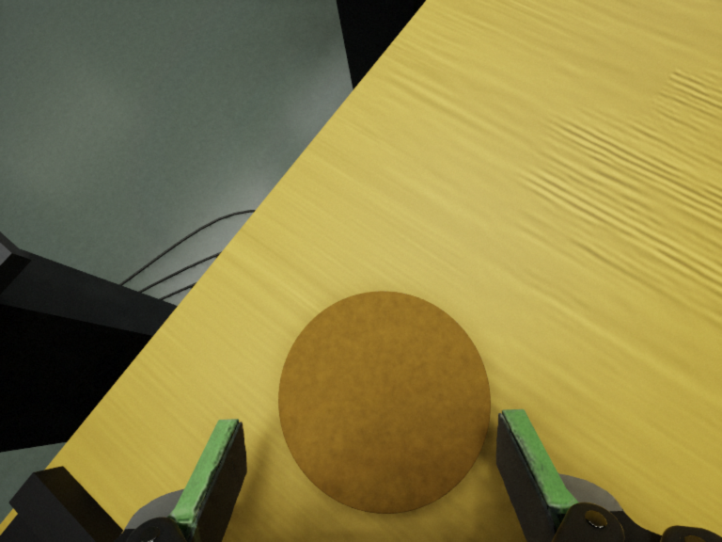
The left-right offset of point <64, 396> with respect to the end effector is 28.5 cm to the left.
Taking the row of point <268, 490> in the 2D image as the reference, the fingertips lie above it.
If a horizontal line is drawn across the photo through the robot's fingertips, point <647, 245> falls above it.
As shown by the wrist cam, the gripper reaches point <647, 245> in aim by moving up.
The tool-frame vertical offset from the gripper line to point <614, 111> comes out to 11.1 cm up.
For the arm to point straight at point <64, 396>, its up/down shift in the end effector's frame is 13.4 cm down.
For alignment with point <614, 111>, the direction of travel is right.
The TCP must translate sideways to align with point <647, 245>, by 12.2 cm to the right.
